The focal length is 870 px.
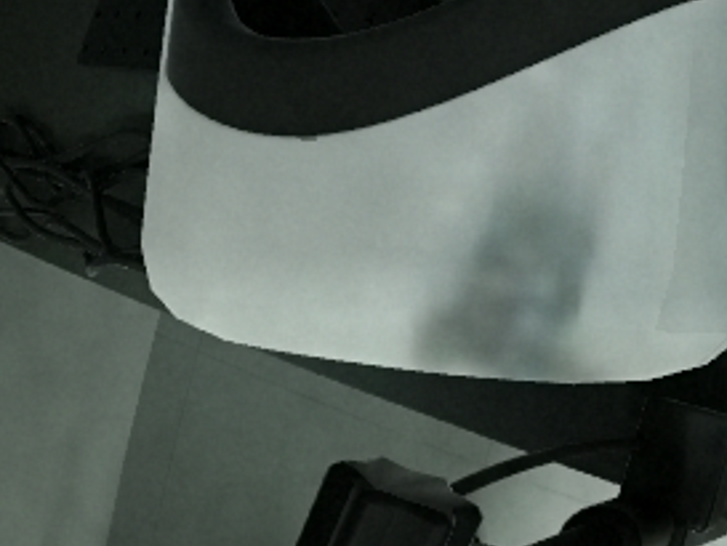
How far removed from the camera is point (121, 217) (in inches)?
19.93

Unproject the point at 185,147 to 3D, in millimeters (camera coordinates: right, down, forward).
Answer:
(-49, -33, 232)

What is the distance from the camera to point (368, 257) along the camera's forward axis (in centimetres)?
18.8

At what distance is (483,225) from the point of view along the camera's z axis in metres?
0.175

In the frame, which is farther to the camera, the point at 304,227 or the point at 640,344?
the point at 304,227

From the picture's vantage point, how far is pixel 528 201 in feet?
0.563

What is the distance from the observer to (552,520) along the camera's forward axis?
1.103m

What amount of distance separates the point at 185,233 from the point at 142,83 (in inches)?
13.65

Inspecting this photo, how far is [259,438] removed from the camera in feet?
4.670

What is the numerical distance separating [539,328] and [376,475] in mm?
66

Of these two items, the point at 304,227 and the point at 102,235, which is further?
the point at 102,235

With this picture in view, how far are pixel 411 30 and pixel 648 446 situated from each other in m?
0.176

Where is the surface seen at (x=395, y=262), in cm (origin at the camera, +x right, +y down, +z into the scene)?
(0.7, -0.2, 18.5)

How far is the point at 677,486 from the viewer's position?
0.911ft

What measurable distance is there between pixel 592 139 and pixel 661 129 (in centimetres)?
1.5

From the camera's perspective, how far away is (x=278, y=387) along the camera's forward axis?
1418mm

